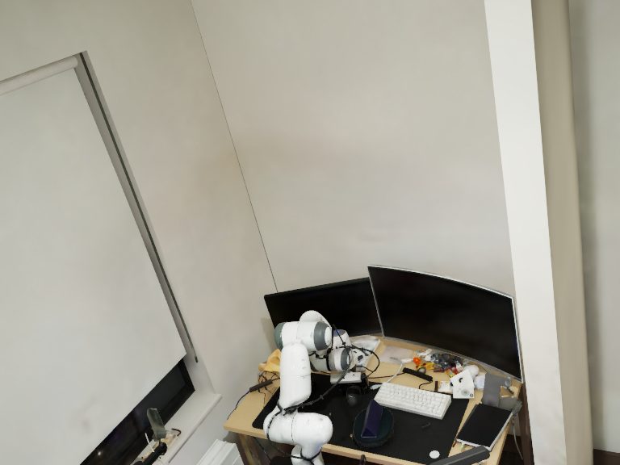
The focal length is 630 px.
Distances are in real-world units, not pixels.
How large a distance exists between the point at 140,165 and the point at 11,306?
0.755 m

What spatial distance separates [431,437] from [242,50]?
73.84 inches

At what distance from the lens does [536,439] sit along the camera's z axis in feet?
7.563

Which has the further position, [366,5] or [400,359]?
[400,359]

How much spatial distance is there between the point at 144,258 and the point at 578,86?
1.894 m

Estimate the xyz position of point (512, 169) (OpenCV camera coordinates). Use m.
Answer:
(0.596, -0.184, 1.851)

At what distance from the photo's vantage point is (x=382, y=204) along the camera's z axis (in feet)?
9.669

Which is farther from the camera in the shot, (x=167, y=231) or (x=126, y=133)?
(x=167, y=231)

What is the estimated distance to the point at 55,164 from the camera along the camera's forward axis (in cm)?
236.7

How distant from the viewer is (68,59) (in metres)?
2.392

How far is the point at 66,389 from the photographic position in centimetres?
242.6

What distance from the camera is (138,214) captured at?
2694 mm

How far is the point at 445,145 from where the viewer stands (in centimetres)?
266.0

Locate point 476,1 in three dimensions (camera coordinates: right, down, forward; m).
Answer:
(0.617, -0.856, 2.324)

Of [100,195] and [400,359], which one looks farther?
[400,359]

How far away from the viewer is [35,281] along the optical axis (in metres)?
2.299

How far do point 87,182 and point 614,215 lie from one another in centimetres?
209.2

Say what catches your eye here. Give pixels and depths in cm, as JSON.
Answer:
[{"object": "grey stand", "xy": [508, 403], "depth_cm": 257.2}, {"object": "large monitor", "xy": [452, 324], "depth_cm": 271.6}, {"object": "white keyboard", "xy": [438, 400], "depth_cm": 264.5}, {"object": "black notebook", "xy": [485, 420], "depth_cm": 249.8}]
